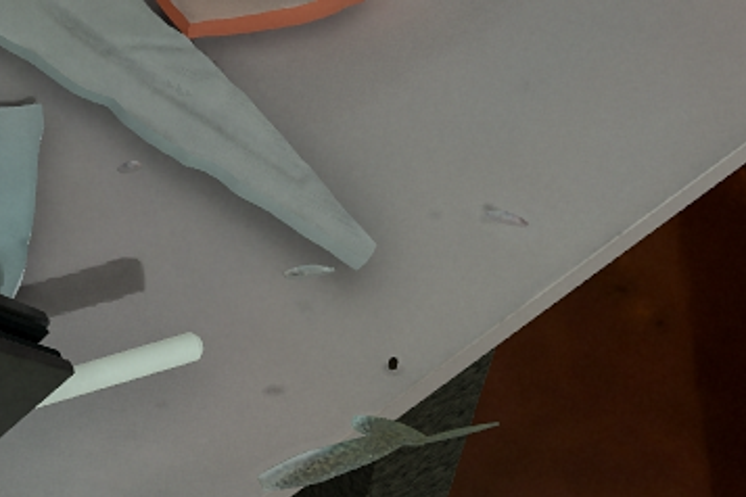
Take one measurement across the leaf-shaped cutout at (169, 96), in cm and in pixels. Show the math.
Real size ≈ 2.7 cm
Endpoints: (143, 139), (199, 50)
Size in the image = sqrt((199 - 143)^2 + (139 - 50)^2) = 105 px
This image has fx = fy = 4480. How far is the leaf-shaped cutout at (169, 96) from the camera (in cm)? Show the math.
Distance = focal length * real size / size in the image = 4480 * 2.7 / 105 = 115.2 cm
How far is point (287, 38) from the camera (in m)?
1.18
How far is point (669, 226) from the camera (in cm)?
207.2
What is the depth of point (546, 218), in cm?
116.6
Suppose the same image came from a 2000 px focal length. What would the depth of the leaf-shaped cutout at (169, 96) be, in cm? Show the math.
Distance = focal length * real size / size in the image = 2000 * 2.7 / 105 = 51.4 cm
